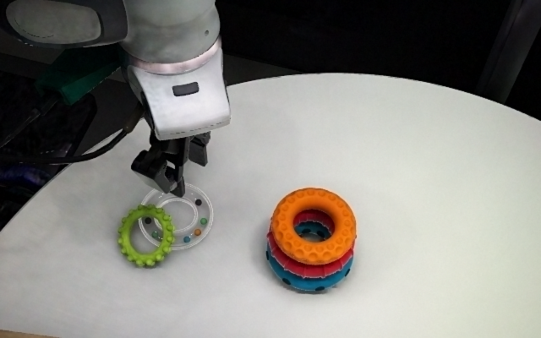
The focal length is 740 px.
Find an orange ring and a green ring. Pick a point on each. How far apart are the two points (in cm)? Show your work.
Orange ring: pixel (295, 203), depth ≈ 77.4 cm
Green ring: pixel (161, 248), depth ≈ 79.4 cm
Gap in the image plane ≈ 15.2 cm
Depth gap = 79.4 - 77.4 = 2.0 cm
Distance = √(gap in the image plane² + depth gap²) = √(15.2² + 2.0²) = 15.3 cm
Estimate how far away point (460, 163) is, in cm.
90.9
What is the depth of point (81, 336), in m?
0.761
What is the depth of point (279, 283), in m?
0.806
